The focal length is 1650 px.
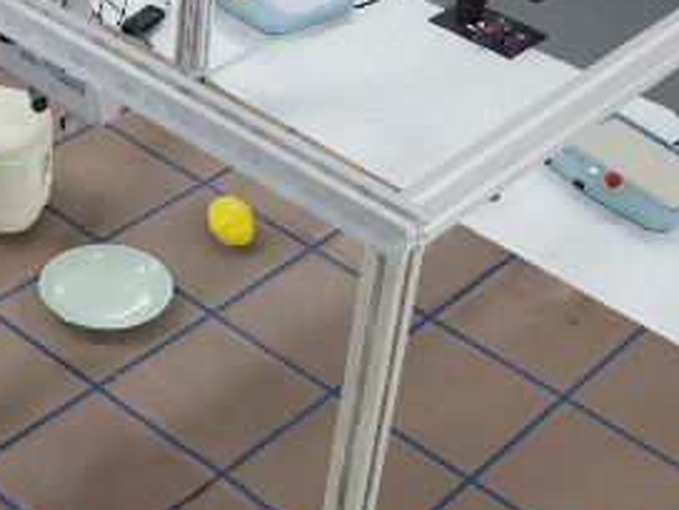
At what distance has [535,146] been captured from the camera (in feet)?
3.989

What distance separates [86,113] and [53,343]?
17.61 inches

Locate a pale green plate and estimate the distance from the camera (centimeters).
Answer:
(98,273), 250.6 centimeters

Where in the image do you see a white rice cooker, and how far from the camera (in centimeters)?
[1,188], 248.9 centimeters

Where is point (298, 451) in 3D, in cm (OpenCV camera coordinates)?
(-5.7, 27.0, 226.6)

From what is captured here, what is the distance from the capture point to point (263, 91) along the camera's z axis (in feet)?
10.297

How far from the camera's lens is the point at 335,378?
2.393m

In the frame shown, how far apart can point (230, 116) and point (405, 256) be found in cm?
17.7

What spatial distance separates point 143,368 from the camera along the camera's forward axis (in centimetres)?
236.1

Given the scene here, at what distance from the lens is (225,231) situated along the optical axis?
2584 mm

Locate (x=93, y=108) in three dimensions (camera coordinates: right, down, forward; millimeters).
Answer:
(-307, -182, 2049)

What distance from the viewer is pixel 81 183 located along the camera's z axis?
8.847 feet

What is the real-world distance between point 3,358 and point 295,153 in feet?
4.181

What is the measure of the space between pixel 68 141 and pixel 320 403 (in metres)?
0.739

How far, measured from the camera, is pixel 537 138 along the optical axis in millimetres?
1212

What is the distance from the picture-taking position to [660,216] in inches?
113.95
